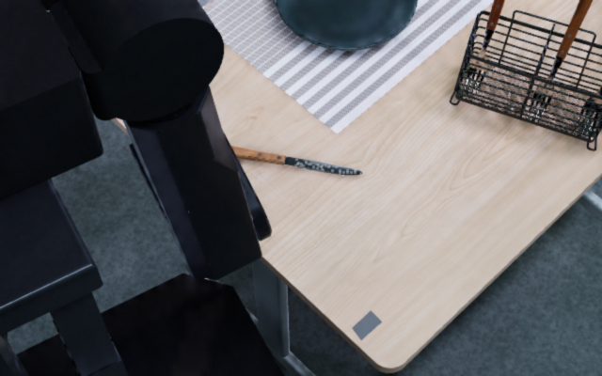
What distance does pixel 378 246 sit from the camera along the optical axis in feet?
4.569

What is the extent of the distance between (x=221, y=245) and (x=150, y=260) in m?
0.884

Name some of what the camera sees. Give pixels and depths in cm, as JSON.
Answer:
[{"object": "black wire utensil holder", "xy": [468, 48], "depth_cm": 140.0}, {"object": "wooden handled utensil", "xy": [576, 23], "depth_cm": 136.7}, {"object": "knife", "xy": [260, 154], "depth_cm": 145.3}]

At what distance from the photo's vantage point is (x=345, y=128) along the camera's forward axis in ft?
4.880

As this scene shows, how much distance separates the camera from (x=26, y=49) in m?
0.861

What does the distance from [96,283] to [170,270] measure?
113.9 centimetres

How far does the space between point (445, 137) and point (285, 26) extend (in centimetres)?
29.7

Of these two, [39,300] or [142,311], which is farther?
[142,311]

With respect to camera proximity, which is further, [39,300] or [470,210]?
[470,210]

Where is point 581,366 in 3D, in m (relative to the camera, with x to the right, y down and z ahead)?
(0.515, 0.327, 1.951)

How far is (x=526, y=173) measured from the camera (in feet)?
4.755

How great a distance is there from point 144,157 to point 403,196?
492 millimetres

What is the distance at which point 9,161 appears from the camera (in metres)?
0.886

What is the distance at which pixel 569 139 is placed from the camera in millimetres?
1477

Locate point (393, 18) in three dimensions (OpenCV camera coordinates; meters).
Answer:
(0.137, -0.251, 1.572)

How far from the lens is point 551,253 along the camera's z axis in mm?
2068

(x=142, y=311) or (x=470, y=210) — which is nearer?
(x=470, y=210)

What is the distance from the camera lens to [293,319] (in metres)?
1.997
